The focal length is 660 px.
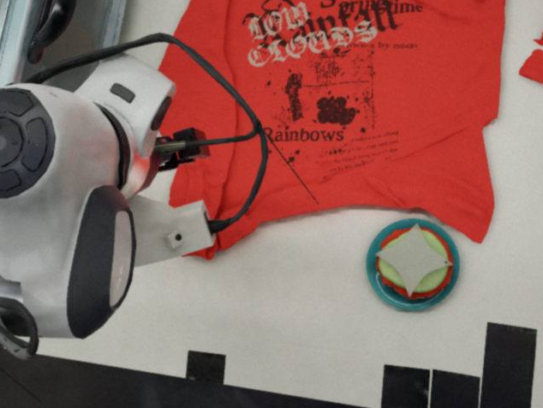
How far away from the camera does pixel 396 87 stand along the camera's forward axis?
777mm

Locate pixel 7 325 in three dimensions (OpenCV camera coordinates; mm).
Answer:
(-180, 83, 451)

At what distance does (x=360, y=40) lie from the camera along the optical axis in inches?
31.50

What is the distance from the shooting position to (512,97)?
0.74 m

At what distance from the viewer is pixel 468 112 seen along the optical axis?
0.74 m

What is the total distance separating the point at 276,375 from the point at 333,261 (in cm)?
15.0

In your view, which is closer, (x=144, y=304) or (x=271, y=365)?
(x=271, y=365)

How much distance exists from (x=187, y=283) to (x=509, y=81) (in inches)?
17.63

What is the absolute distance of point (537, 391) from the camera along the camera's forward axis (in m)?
0.68

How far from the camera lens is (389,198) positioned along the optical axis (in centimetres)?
75.1

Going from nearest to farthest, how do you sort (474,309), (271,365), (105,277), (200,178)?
(105,277), (474,309), (271,365), (200,178)

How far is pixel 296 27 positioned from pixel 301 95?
90 mm

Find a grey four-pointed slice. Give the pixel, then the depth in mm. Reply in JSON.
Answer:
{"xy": [411, 269], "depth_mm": 706}

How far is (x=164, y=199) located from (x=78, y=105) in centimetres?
41.6

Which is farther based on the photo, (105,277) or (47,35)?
(47,35)

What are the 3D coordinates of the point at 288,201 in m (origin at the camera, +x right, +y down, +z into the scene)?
(0.020, -0.003, 0.789)

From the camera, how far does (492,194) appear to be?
0.72 m

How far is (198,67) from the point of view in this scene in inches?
33.80
